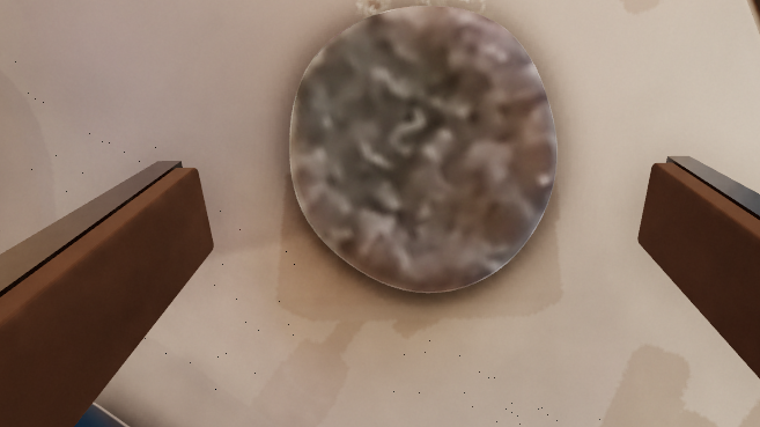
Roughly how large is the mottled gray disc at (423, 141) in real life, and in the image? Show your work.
Physical span ~ 6.5 cm
Edge pixels: (423, 6), (423, 292)
Span in the image = 292 - 6 = 286 px
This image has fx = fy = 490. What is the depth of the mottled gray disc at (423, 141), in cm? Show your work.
Depth = focal length * physical span / span in the image = 490 * 6.5 / 286 = 11.1 cm
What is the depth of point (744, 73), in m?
0.121
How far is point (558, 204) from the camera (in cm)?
12.1
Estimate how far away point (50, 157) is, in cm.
11.6
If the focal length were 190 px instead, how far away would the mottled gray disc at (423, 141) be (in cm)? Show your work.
Depth = focal length * physical span / span in the image = 190 * 6.5 / 286 = 4.3 cm
